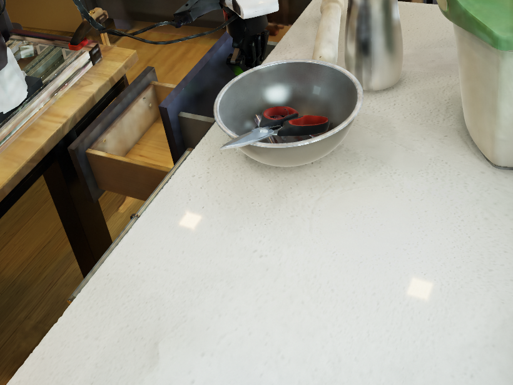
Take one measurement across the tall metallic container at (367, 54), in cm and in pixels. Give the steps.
Actual size ≈ 8.0 cm
Edge pixels: (344, 32), (402, 32)
Size in the image = 402 − 344 = 58 px
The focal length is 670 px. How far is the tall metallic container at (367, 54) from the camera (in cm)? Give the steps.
Distance = focal length × actual size / size in the image = 670 × 8.0 / 58 = 92.4 cm
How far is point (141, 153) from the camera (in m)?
1.500
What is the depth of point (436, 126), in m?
0.922
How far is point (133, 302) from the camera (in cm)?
78.1
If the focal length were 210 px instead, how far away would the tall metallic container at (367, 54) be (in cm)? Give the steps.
Distance = focal length × actual size / size in the image = 210 × 8.0 / 58 = 29.0 cm
